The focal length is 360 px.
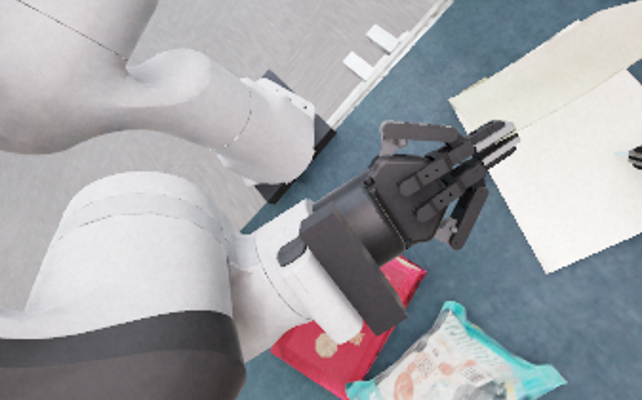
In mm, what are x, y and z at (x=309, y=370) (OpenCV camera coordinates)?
(-3, 262, 567)

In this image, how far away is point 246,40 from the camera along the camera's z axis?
198.6 centimetres

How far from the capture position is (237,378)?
0.191 meters

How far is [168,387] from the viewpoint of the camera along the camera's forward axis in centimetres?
16.3

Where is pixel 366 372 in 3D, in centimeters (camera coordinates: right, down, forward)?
(7.8, 25.0, 51.8)

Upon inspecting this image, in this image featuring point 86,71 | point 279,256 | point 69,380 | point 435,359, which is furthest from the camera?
point 435,359

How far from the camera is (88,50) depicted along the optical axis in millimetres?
369

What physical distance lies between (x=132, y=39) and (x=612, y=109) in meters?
0.569

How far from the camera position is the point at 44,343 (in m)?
0.154

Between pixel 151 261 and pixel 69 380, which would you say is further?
pixel 151 261

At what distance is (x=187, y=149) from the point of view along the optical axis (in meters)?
2.035

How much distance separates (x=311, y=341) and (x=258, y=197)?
1.186 m

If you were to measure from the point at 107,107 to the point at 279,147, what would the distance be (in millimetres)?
232

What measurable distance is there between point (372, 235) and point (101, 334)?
0.529ft

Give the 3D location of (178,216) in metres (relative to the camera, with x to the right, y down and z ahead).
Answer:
(-0.078, 0.010, 0.237)

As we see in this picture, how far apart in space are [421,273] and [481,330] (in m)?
0.113

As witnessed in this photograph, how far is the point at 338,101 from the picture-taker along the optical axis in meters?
1.591

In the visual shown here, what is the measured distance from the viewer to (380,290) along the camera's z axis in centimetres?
22.9

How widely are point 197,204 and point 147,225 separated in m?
0.041

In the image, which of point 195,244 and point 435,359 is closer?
point 195,244

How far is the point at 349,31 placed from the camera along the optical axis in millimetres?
1641

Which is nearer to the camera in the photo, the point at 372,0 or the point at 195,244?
the point at 195,244

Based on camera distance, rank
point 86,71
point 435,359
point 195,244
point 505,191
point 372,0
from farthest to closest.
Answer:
point 372,0, point 505,191, point 435,359, point 86,71, point 195,244
